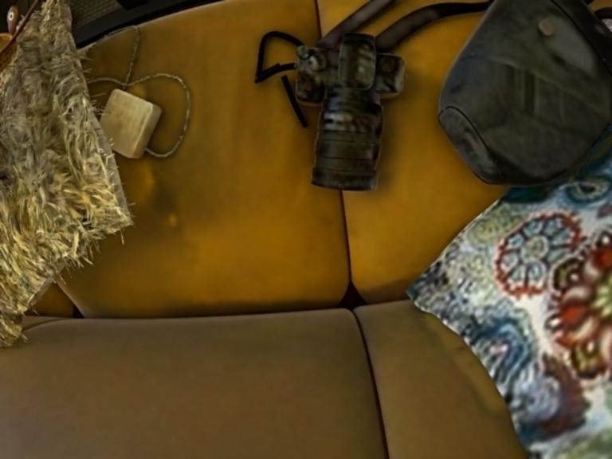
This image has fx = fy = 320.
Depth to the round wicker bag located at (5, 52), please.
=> The depth is 8.1 inches.
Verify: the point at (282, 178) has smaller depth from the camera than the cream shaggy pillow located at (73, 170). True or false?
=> False.
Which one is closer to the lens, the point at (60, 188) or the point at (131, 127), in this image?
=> The point at (60, 188), it seems.
